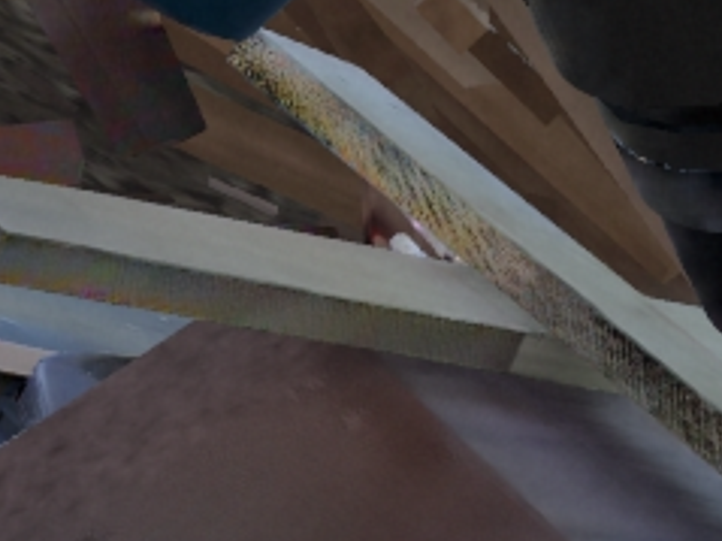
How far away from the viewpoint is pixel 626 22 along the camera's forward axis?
1.083m

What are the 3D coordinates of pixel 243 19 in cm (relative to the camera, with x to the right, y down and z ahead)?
(-2.7, -5.7, 140.1)

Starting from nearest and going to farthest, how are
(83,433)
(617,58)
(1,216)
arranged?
1. (617,58)
2. (1,216)
3. (83,433)

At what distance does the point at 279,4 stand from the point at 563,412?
50.9 centimetres

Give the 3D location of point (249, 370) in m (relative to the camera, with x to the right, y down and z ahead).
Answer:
(-0.034, 0.030, 1.876)

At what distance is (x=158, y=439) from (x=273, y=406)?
36mm

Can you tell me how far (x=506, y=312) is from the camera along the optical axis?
190.2 centimetres

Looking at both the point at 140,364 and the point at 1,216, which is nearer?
the point at 1,216

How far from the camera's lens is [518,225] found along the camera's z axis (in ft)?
6.361

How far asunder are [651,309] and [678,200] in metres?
0.803

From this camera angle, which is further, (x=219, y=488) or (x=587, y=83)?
(x=219, y=488)

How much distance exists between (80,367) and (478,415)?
351 mm

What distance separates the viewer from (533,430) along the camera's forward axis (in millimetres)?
1870

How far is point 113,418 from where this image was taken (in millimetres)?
1876

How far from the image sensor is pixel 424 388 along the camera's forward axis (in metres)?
1.859

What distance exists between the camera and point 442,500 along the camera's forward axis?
5.940ft

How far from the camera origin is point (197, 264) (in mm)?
1804

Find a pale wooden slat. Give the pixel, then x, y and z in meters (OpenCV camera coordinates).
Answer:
(705, 403), at (0.104, 0.040, 1.856)
